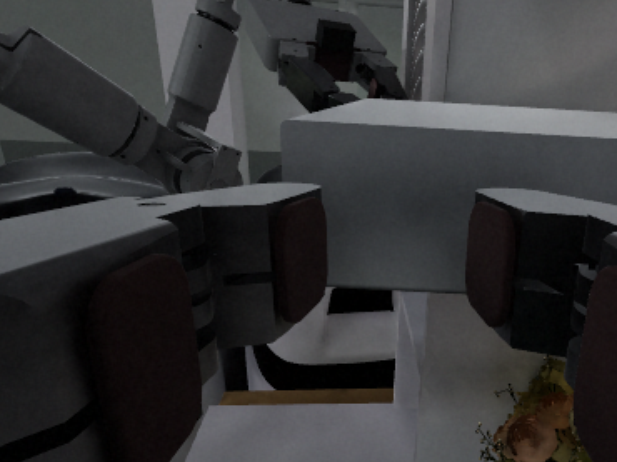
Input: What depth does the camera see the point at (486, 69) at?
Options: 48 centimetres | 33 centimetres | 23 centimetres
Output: 48 centimetres
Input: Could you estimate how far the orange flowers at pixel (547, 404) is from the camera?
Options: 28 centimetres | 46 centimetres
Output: 46 centimetres
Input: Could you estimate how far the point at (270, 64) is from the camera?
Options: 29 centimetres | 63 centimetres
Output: 63 centimetres
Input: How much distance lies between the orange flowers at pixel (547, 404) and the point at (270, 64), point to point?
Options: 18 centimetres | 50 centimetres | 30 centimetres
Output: 50 centimetres
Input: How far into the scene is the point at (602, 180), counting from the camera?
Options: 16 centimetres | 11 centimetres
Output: 16 centimetres
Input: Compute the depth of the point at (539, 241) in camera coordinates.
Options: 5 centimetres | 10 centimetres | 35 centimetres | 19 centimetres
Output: 10 centimetres
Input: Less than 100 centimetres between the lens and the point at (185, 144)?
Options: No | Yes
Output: Yes
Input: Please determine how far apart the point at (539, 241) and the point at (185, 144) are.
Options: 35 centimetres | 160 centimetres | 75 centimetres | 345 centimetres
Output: 75 centimetres
